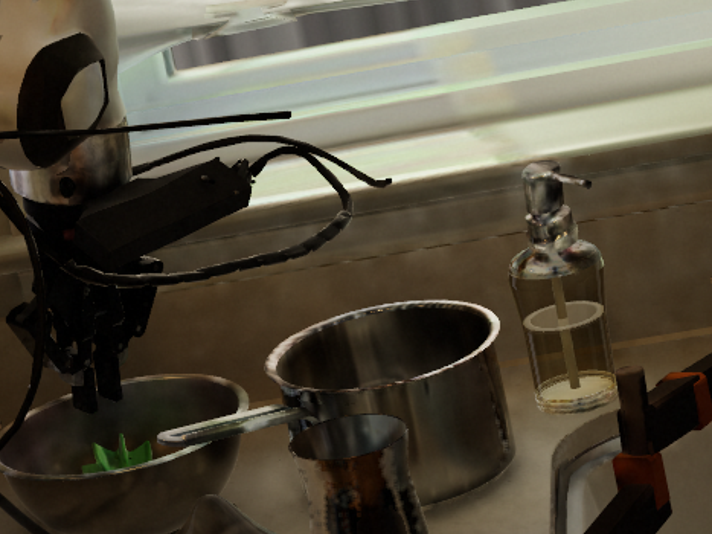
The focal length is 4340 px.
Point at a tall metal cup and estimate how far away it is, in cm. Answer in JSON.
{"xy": [337, 469], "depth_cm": 282.5}
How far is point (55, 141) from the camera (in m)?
2.95
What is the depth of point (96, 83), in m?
2.99
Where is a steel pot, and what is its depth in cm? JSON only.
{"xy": [420, 369], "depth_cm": 326.6}
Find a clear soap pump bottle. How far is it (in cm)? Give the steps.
Position in the image: (563, 304)
Edges: (524, 335), (608, 322)
Span in pixels = √((608 − 524)² + (335 − 322)²) = 85 px
True span ≈ 6.3 cm
Depth = focal length × true span ÷ span in pixels = 4340 × 6.3 ÷ 85 = 321.7 cm
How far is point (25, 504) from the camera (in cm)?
319.9
